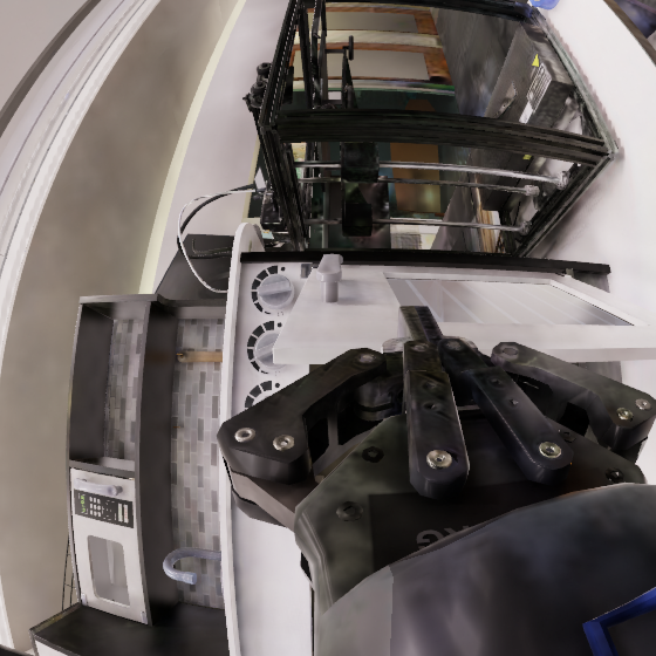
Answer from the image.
Which has the larger depth value, the blue tape roll at pixel (542, 1) or the point at (115, 654)? Tell me briefly.
The blue tape roll at pixel (542, 1) is further.

Which has the larger depth value, the point at (352, 519) or the point at (582, 342)? Tell me briefly.
The point at (582, 342) is further.

Which has the larger depth value, the point at (211, 631) or the point at (375, 467)? Tell me briefly.
The point at (211, 631) is further.

Which has the larger depth value, the point at (291, 70) or the point at (309, 104)? Tell me briefly.
The point at (309, 104) is further.

